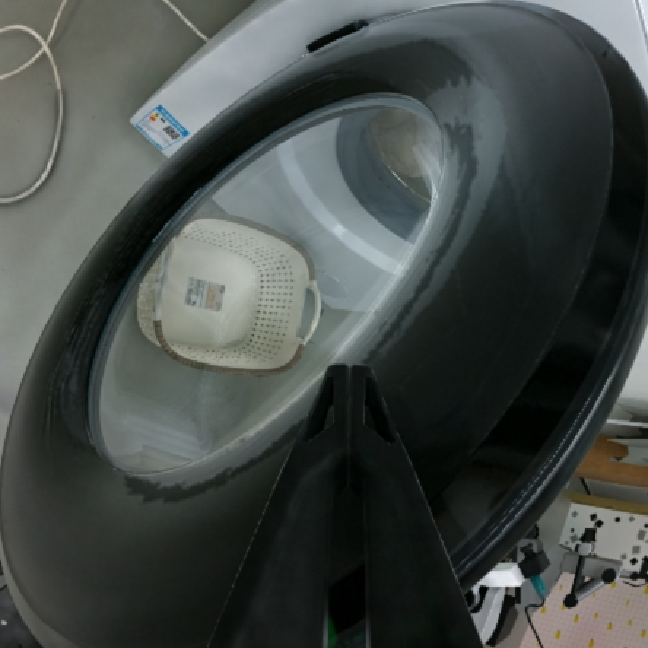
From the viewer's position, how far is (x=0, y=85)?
0.46 metres

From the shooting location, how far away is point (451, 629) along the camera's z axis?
0.04 metres

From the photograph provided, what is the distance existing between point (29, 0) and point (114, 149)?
0.33m

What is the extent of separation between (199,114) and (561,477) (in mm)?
597

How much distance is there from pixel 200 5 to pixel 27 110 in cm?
42.0

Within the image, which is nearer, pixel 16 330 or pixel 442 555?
pixel 442 555

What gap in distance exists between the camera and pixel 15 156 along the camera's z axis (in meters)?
0.50

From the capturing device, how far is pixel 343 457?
7.4 centimetres

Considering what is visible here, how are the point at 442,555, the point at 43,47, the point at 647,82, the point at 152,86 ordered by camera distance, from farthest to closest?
1. the point at 152,86
2. the point at 43,47
3. the point at 647,82
4. the point at 442,555

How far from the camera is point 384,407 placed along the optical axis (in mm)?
82

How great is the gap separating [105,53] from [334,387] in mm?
783

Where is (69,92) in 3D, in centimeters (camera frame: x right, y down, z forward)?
(-42.6, -37.0, 54.6)

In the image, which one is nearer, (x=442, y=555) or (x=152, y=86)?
(x=442, y=555)

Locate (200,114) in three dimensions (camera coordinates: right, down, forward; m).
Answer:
(-0.174, -0.284, 0.523)

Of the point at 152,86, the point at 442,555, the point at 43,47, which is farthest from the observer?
the point at 152,86

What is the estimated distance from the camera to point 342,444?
7.4 cm

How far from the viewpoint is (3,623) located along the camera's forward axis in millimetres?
368

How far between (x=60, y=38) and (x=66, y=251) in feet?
1.20

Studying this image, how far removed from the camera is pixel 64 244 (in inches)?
23.03

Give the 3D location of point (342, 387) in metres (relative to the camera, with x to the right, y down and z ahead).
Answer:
(0.004, 0.013, 0.088)

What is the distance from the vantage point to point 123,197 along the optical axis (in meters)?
0.65

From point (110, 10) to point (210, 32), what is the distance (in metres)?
0.22
